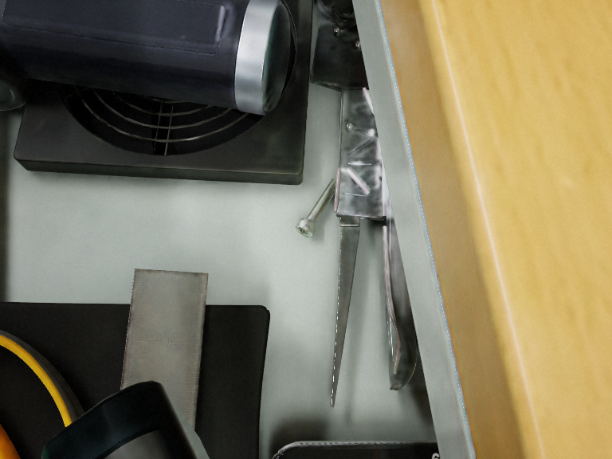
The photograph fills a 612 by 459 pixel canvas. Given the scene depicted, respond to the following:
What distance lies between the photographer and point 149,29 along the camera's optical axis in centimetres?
24.1

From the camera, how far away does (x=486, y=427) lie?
0.12 m

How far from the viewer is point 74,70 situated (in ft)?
0.82

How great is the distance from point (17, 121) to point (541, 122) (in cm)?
24.9

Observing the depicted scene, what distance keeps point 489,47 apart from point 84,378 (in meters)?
0.17

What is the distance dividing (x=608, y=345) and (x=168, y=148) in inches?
8.60

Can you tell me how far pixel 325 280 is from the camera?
0.865 ft

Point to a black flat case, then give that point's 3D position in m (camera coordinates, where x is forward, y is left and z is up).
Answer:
[225,410], at (0.213, 0.028, -0.062)

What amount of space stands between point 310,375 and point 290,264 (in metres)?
0.05

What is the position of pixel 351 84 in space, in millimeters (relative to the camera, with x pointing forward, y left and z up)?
(284, -21, 66)

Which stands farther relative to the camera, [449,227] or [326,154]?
[326,154]

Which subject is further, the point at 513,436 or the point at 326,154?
the point at 326,154

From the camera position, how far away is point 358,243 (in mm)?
259

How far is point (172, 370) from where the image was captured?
0.21m

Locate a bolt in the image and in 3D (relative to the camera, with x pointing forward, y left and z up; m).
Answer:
(307, 226), at (0.262, -0.001, 0.001)

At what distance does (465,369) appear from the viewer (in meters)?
0.13

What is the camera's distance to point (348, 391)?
249 mm

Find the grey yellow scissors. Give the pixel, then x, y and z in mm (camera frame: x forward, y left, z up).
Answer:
[64, 397], at (199, 78, -54)

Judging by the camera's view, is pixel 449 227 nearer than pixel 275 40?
Yes

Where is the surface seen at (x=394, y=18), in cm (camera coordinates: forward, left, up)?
(15.5, -2.2, 5.3)
